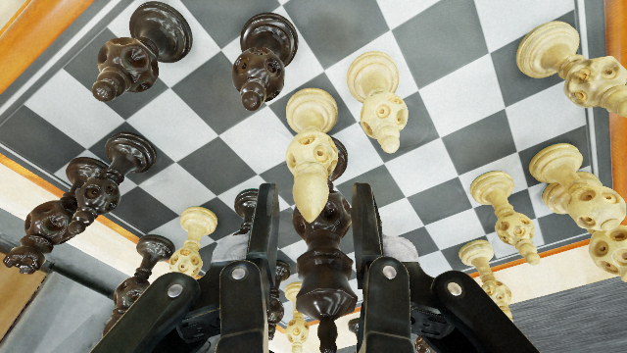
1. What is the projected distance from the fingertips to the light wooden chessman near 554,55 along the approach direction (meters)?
0.058 meters more.
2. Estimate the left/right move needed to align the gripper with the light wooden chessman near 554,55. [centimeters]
Looks like 11.6 centimeters right.
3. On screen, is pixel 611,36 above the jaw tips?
Yes.
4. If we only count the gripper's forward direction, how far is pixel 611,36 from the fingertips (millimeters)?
About 74 millimeters, forward only.
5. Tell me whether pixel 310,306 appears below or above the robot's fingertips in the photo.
In the photo, pixel 310,306 is below the robot's fingertips.
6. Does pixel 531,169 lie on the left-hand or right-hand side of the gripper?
That's right.
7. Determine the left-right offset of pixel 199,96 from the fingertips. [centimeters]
That's 6.7 centimeters left.
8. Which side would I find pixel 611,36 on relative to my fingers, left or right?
Going by the photo, right.
